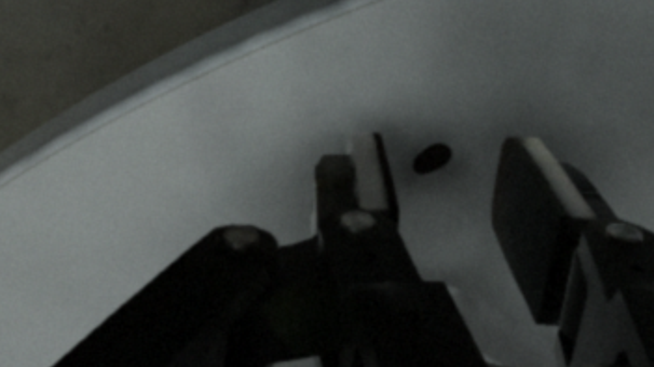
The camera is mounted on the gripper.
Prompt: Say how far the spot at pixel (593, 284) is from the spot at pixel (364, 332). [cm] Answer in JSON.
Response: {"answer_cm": 4.2}

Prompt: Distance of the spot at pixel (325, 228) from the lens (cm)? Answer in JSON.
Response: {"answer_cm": 12.5}

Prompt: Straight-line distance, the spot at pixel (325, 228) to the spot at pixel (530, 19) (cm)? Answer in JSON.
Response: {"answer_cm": 7.3}

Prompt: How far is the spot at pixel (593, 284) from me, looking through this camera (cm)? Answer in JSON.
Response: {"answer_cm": 12.0}

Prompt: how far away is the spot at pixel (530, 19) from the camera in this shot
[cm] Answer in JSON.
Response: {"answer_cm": 16.8}

